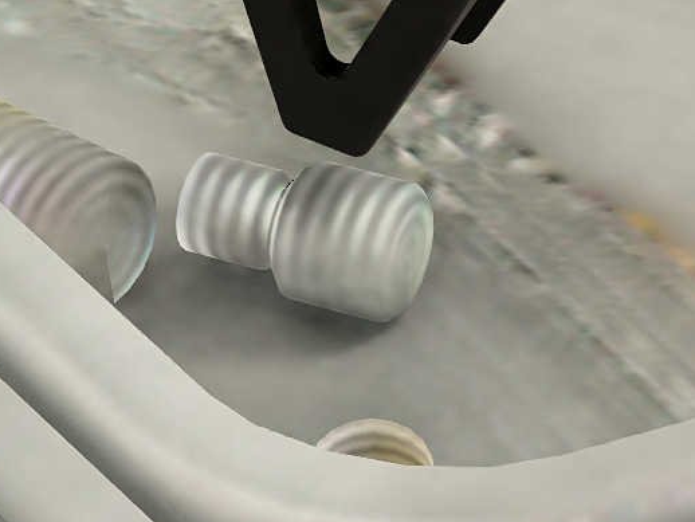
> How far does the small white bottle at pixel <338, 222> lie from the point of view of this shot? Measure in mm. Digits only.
668
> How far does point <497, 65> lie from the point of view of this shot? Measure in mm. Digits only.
761
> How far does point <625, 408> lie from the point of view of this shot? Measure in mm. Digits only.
659
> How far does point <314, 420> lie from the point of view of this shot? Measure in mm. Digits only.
654
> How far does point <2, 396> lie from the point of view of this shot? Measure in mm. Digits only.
465
